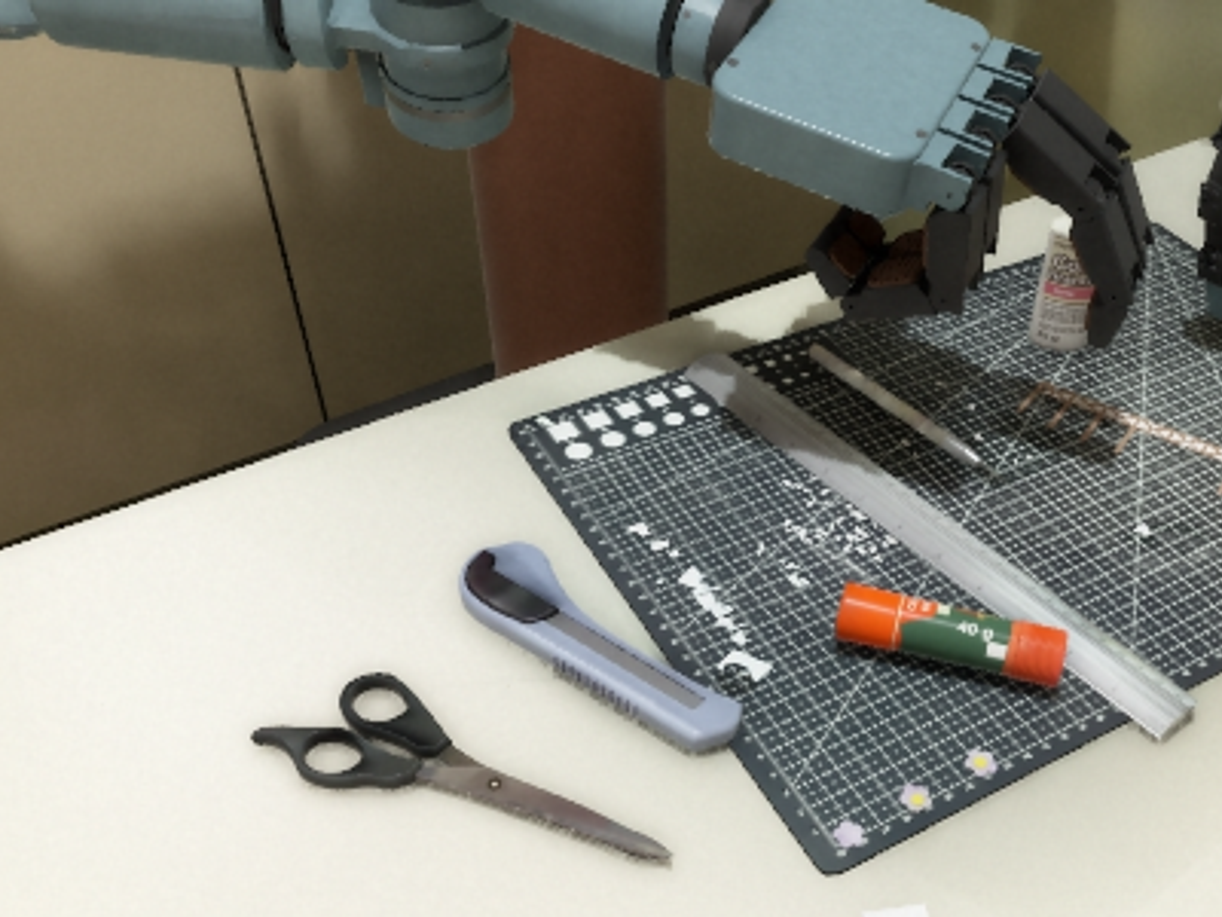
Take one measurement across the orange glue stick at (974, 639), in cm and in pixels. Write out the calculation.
True size ≈ 7.0 cm
Opposite edges: (895, 622), (1062, 659)
Apparent size = sqrt((1062 - 895)^2 + (659 - 622)^2) = 171 px
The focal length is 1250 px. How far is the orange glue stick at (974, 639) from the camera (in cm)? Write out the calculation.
Distance = focal length * true size / apparent size = 1250 * 7.0 / 171 = 51.2 cm
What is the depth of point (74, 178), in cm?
123.5
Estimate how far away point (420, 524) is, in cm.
58.9
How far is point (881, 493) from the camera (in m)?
0.607
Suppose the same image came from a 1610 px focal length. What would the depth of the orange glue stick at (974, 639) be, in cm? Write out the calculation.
Distance = focal length * true size / apparent size = 1610 * 7.0 / 171 = 65.9 cm
